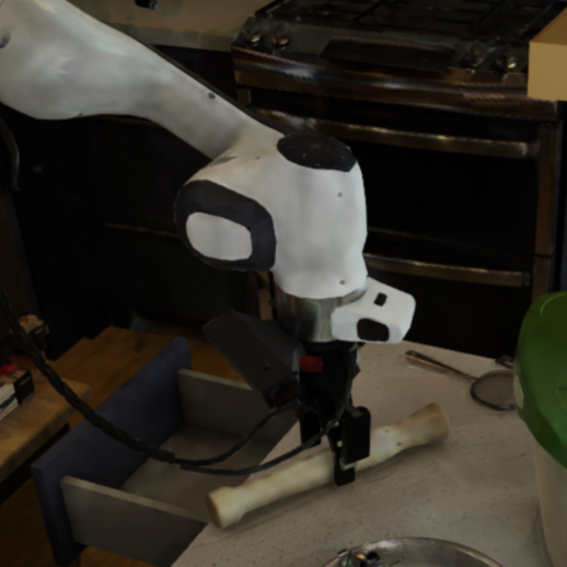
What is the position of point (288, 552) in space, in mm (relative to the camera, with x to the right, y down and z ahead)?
(4, 263, 1089)

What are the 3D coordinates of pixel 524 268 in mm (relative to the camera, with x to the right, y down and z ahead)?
(536, -34, 2483)

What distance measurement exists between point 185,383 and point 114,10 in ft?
5.126

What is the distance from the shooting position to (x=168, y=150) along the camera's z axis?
2.869 m

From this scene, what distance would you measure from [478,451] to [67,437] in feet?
1.618

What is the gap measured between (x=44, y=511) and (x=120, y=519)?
95mm

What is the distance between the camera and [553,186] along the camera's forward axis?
2365 millimetres

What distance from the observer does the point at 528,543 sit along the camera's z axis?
1068mm

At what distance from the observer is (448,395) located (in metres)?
1.306

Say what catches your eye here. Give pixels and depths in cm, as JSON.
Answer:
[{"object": "wooden rolling pin", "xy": [234, 505], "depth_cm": 111.4}]

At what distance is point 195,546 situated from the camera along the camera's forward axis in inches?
43.63

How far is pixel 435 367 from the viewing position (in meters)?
1.355

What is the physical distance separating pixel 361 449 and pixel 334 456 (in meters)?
0.037

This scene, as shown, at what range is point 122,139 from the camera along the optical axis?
2.918m

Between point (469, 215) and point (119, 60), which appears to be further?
point (469, 215)

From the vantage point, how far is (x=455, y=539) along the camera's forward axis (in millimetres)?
1083
